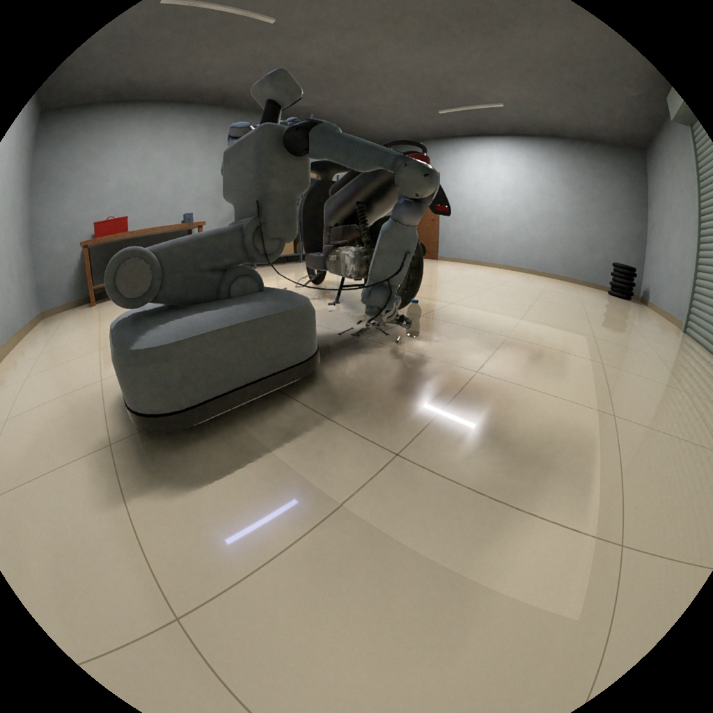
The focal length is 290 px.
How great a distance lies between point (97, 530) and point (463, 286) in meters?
2.978

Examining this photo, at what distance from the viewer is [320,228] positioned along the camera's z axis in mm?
2067

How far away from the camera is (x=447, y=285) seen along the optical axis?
103.50 inches

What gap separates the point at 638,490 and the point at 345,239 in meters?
1.584

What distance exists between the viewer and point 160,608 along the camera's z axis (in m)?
0.218

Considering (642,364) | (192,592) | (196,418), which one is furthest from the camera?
(642,364)

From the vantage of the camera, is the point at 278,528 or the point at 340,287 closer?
the point at 278,528

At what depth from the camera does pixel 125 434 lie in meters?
0.557

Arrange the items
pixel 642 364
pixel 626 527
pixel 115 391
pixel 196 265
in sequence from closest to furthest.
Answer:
pixel 626 527 → pixel 196 265 → pixel 115 391 → pixel 642 364

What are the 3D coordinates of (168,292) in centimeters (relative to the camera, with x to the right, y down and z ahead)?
(-48.2, -16.5, 61.1)

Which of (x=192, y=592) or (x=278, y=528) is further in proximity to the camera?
(x=278, y=528)

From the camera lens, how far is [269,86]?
1.990 feet

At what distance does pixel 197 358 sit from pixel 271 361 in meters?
0.194

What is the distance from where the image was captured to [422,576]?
312 millimetres

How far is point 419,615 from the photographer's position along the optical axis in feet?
0.841

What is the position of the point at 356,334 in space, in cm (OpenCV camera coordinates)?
(0.2, -9.5, 124.6)

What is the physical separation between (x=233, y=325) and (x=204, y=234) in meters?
0.301

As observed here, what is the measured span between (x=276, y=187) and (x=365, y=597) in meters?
0.936

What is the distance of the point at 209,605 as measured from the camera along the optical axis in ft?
0.808

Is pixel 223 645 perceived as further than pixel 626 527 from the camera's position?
No

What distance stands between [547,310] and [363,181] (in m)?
1.661

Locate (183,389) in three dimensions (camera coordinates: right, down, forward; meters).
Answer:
(-0.363, 0.069, 0.523)

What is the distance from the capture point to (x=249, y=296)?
0.751 m
